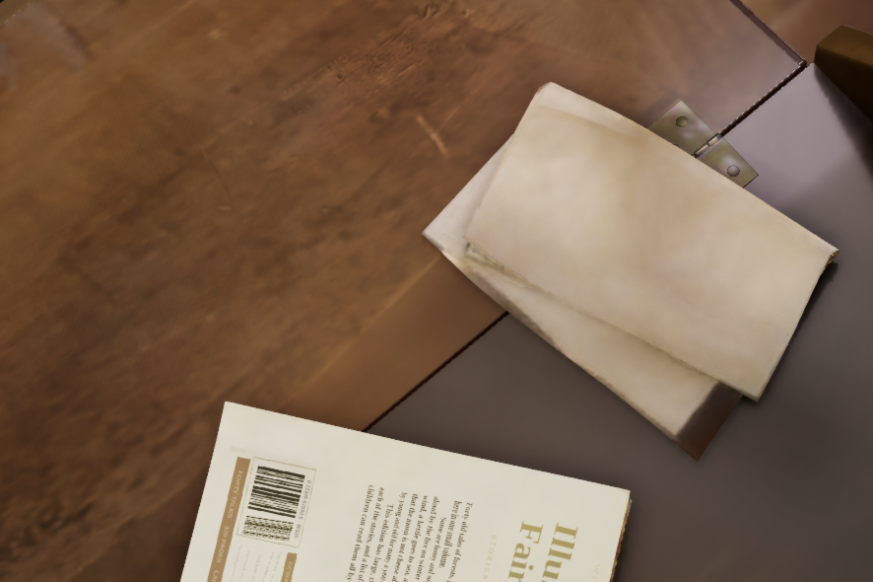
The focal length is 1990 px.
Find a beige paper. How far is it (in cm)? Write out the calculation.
Position in the image: (659, 292)
Endpoints: (502, 145), (778, 363)
Size in pixels = √((778 - 502)² + (363 - 145)²) = 352 px
Physical size ≈ 17.6 cm
Depth = focal length · physical size / size in pixels = 1990 · 17.6 / 352 = 99.5 cm
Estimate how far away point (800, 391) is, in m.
0.969
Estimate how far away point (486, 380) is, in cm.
98.4
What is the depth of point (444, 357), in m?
0.989
